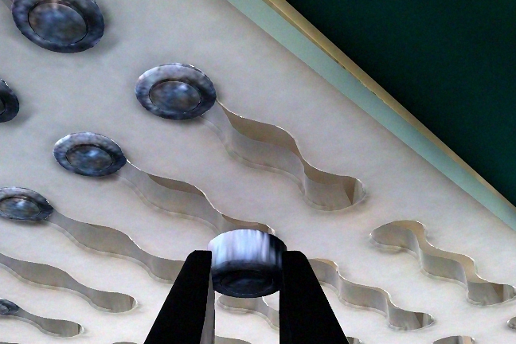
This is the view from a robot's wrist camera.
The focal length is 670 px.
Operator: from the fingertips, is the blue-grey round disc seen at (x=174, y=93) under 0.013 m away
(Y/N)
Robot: N
